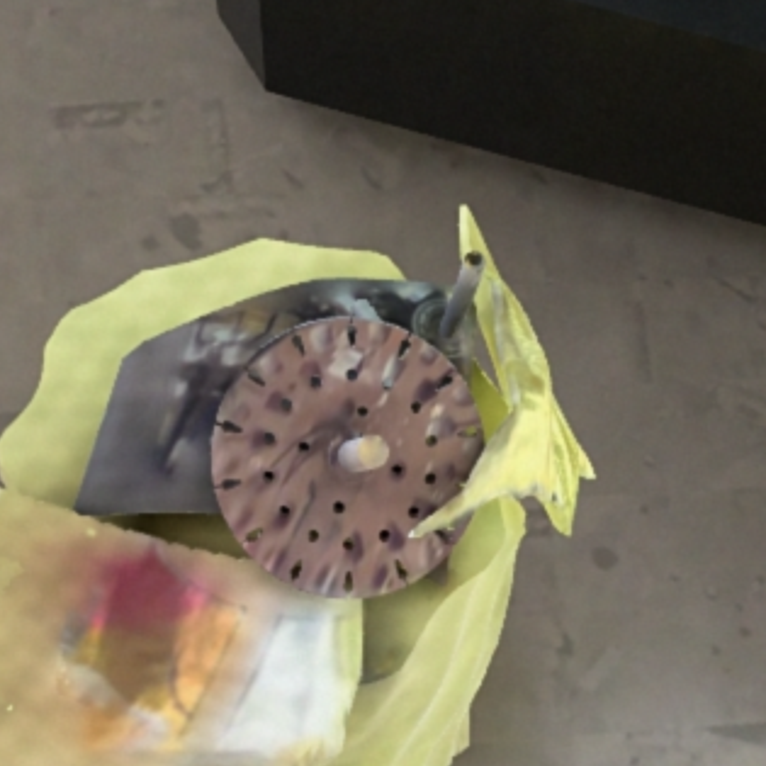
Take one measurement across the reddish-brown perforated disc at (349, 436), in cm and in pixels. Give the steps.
Real span ~ 13.0 cm
Edge pixels: (321, 595), (370, 318)
Span in pixels = sqrt((370 - 321)**2 + (595 - 318)**2) = 281 px
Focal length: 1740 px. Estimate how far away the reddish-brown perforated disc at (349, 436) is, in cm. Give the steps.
Distance from the camera = focal length * real span / span in pixels = 1740 * 13.0 / 281 = 80.5 cm
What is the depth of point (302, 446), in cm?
83.1
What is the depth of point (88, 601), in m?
0.788
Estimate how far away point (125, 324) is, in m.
0.880
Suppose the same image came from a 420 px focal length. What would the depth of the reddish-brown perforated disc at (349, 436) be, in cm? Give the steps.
Distance from the camera = focal length * real span / span in pixels = 420 * 13.0 / 281 = 19.4 cm
